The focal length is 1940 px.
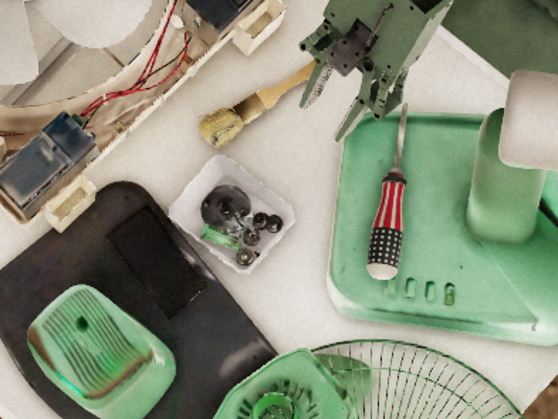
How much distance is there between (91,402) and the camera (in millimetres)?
1792

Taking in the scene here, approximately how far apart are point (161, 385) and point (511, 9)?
2.562ft

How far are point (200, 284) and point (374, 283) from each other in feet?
0.573

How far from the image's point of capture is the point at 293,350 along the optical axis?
1943mm

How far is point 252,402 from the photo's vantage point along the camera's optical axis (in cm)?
188.3

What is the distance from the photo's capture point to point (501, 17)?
2408 millimetres

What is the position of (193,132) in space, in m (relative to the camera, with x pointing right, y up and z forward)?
(-0.088, 0.079, 2.011)

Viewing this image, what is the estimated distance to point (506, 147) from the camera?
5.122 feet

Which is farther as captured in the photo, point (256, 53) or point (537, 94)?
point (256, 53)

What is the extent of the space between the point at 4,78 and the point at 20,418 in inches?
13.39

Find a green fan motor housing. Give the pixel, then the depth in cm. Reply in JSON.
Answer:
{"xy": [119, 354], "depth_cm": 179.9}

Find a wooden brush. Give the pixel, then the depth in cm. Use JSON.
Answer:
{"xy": [213, 122], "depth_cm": 198.5}

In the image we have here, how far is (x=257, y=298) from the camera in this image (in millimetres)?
1959

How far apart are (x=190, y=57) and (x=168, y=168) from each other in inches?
4.59

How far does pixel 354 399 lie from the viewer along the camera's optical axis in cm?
190.7

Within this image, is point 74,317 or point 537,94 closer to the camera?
point 537,94

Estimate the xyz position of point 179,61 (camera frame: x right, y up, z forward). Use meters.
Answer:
(-0.101, 0.150, 1.975)

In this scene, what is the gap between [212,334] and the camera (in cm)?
193.9
